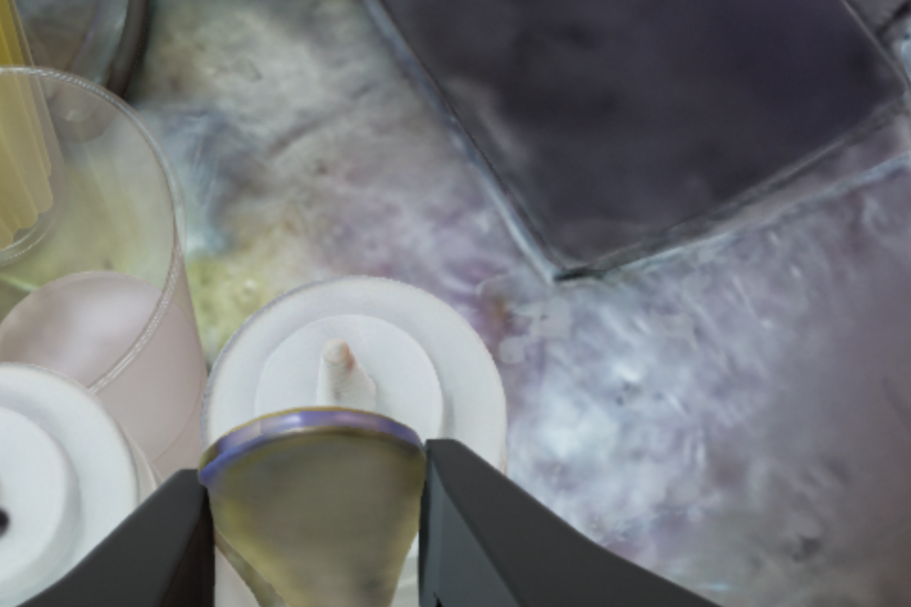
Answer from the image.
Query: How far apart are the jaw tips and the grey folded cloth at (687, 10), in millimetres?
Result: about 434 millimetres
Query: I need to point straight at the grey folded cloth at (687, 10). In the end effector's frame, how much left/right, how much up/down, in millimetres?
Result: right 130 millimetres and down 84 millimetres
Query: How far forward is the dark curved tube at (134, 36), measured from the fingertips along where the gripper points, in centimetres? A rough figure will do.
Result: about 43 centimetres
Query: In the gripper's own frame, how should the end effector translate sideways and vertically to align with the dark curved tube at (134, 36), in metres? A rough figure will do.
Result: left 0.06 metres and down 0.10 metres
